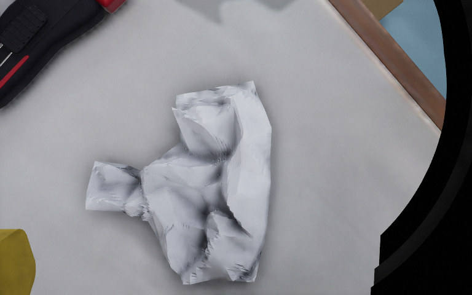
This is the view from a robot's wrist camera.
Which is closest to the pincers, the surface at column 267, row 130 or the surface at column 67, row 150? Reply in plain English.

the surface at column 267, row 130

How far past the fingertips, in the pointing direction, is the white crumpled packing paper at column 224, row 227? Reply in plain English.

0.116 m or so.

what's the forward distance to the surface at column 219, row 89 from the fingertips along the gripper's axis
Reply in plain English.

I'd say 0.158 m.

